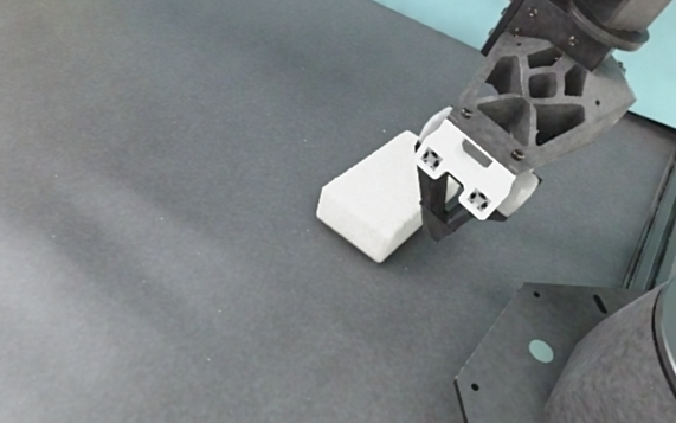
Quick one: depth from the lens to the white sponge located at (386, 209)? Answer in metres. From where the picture was taken, the white sponge located at (386, 209) is about 0.336 meters away.
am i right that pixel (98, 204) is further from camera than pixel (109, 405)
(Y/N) Y
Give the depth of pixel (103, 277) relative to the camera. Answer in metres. The depth at pixel (103, 277) is 0.294 meters.
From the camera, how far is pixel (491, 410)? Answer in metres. The depth of pixel (491, 410) is 0.236 meters.
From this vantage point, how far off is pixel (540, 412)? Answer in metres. Pixel (540, 412) lies at roughly 0.241 meters from the camera.
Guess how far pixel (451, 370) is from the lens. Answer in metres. The camera is separated from pixel (451, 370) by 0.296 meters.
